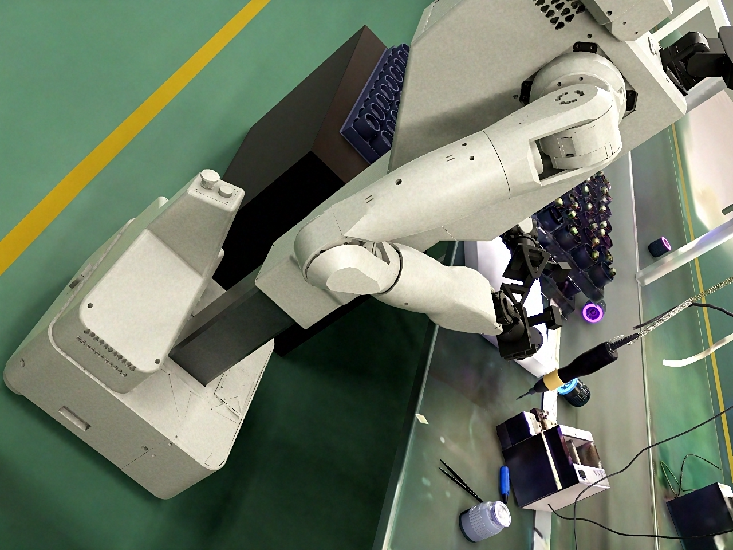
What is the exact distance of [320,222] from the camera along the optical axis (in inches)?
53.39

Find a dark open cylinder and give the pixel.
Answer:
(606, 276)

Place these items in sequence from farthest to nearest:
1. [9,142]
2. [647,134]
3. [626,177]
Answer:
[626,177]
[9,142]
[647,134]

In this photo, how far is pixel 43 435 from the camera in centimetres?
197.4

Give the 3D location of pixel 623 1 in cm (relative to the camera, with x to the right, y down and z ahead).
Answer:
(38.3, -40.8, 130.7)

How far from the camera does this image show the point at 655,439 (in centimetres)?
241.0

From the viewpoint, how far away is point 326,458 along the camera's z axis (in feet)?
8.61

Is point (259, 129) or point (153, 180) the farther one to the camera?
point (259, 129)

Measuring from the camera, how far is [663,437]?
96.90 inches

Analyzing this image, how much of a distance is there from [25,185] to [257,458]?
0.96 meters

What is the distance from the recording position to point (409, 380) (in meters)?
3.16

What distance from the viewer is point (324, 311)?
1.84 meters

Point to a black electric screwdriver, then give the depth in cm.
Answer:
[548, 383], 175.2 cm

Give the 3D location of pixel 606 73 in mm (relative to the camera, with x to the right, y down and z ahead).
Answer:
(379, -319, 1382)

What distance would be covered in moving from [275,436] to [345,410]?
0.35 meters

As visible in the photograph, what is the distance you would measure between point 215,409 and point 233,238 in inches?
22.62

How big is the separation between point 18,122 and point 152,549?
3.963 ft

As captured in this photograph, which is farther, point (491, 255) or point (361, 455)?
point (361, 455)

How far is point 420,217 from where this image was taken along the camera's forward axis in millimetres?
1316
